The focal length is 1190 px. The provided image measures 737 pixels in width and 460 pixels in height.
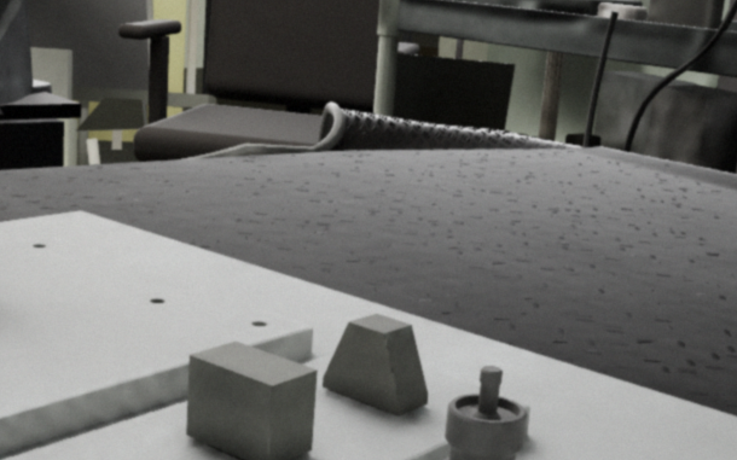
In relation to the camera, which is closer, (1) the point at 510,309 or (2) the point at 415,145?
(1) the point at 510,309

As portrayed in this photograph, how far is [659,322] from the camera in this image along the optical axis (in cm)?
36.9

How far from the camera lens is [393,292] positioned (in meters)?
0.380

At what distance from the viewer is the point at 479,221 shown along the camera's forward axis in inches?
19.30

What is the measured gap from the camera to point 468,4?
1.467 meters

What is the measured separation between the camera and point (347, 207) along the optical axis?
1.633 ft

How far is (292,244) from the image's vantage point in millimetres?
430

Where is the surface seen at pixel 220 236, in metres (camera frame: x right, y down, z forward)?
(-0.054, 0.002, 0.435)

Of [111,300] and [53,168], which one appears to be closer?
[111,300]

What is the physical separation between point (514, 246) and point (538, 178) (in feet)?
0.508

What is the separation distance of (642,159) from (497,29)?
789 millimetres

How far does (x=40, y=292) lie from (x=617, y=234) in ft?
0.853

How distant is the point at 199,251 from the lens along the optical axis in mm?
389

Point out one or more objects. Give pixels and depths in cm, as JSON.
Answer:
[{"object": "grey rectangular block", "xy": [224, 391], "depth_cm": 21.7}, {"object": "dark grey tapered block", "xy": [381, 350], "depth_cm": 24.3}]

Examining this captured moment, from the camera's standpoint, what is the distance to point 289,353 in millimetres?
291

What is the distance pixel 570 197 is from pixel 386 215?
0.372ft

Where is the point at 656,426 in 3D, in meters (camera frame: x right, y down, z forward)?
(0.066, 0.045, 0.269)

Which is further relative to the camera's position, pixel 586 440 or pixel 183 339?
pixel 183 339
